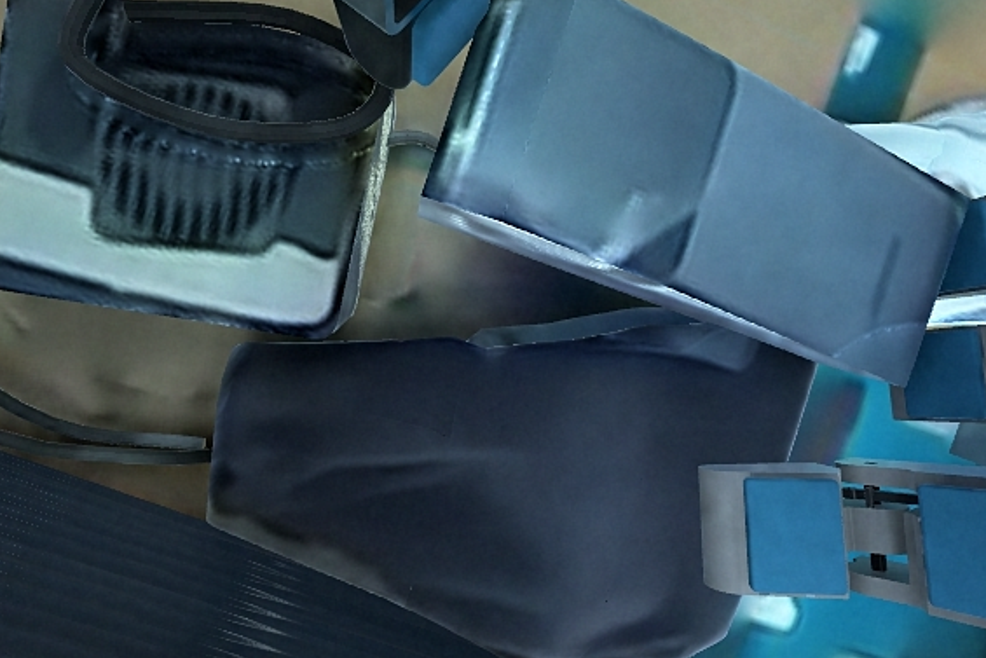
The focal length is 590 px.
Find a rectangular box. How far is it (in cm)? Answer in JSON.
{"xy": [836, 215], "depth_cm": 13.7}
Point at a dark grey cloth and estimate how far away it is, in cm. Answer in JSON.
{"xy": [552, 514], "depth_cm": 15.9}
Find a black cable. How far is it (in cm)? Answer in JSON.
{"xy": [171, 458], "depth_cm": 17.4}
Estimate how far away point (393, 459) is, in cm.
15.9
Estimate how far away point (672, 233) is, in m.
0.12
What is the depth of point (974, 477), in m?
0.11
